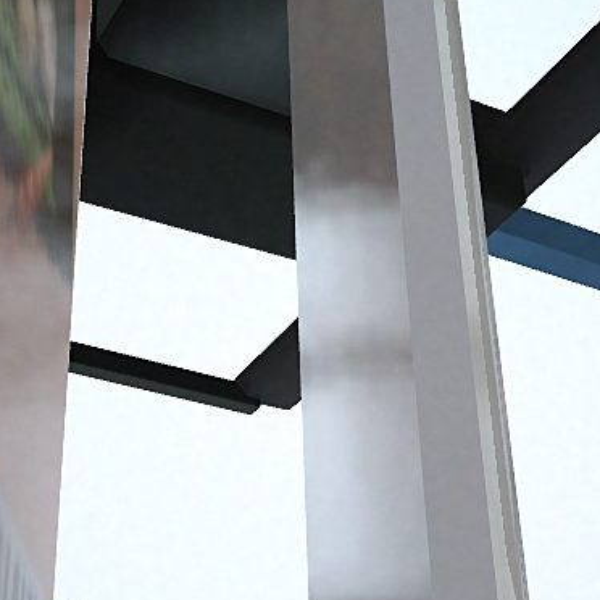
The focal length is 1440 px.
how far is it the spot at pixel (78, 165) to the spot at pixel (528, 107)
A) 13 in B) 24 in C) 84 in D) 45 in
A)
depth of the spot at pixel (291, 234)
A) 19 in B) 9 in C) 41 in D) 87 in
A)
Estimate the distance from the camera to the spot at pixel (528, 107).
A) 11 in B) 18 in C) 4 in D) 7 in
B)
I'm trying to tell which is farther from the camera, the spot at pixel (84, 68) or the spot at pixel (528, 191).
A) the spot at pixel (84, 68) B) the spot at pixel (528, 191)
B)
